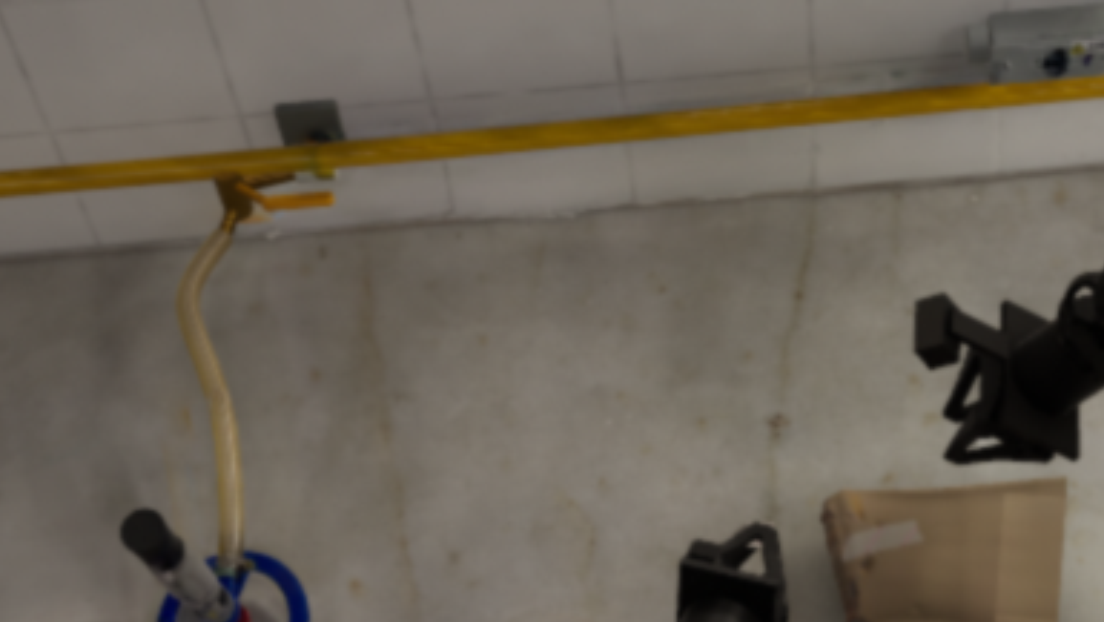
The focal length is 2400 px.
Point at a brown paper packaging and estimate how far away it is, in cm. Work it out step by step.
Pixel: (913, 580)
Opposite edges: (832, 564), (1060, 564)
Size in the image = 1060 − 832 = 228 px
True size ≈ 16.6 cm
Depth = focal length × true size / size in the image = 2400 × 16.6 / 228 = 174.7 cm
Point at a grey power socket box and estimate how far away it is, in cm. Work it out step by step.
Pixel: (1096, 55)
Opposite edges: (1049, 9), (1055, 79)
Size in the image = √((1055 − 1049)² + (79 − 9)²) = 70 px
True size ≈ 5.6 cm
Depth = focal length × true size / size in the image = 2400 × 5.6 / 70 = 192.0 cm
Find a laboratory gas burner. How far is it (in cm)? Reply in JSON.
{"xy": [141, 531], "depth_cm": 161.1}
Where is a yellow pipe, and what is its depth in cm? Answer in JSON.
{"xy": [523, 139], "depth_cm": 193.3}
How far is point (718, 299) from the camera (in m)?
1.99
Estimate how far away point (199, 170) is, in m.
1.94
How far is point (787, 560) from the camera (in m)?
1.83
